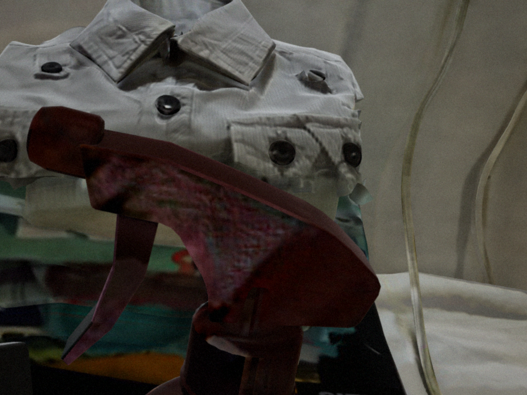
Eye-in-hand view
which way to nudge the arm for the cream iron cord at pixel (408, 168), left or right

right

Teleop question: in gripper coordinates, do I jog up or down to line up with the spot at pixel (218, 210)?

up

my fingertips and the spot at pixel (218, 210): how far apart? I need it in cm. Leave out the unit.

4.6

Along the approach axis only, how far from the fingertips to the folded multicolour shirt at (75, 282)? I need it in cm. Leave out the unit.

20.0

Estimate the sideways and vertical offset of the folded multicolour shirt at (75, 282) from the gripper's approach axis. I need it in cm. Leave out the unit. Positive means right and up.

-10.7, -5.1

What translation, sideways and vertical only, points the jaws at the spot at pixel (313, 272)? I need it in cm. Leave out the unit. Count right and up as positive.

+0.5, +0.7

